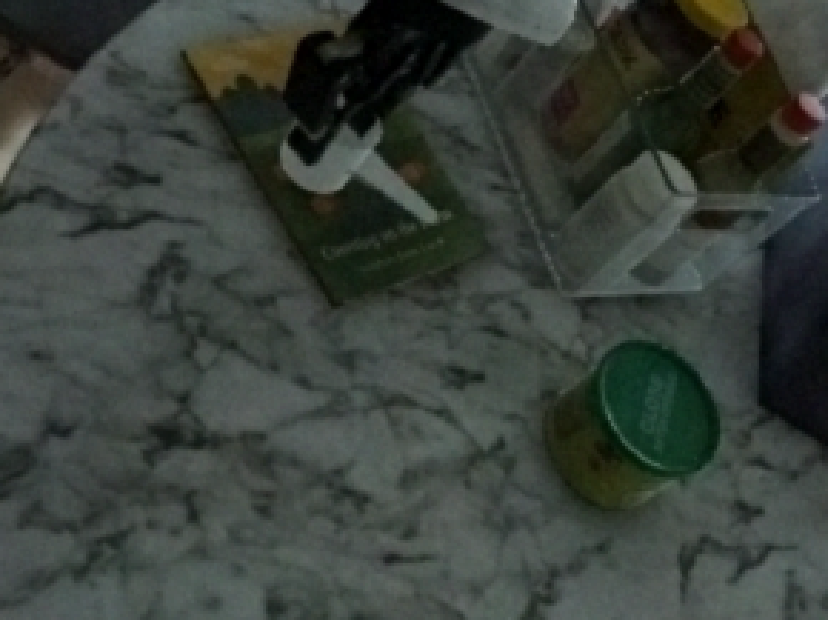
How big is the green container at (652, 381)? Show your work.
Physical size ≈ 8.7 cm
Opposite edges: (602, 355), (709, 462)
Size in pixels = sqrt((709 - 602)^2 + (462 - 355)^2) = 151 px
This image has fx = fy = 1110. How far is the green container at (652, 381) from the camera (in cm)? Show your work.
Distance from the camera = focal length * physical size / size in pixels = 1110 * 8.7 / 151 = 64.0 cm
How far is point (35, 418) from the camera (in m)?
0.52
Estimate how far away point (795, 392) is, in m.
0.79
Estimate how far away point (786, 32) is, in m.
0.78
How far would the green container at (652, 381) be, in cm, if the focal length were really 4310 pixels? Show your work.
Distance from the camera = focal length * physical size / size in pixels = 4310 * 8.7 / 151 = 248.3 cm
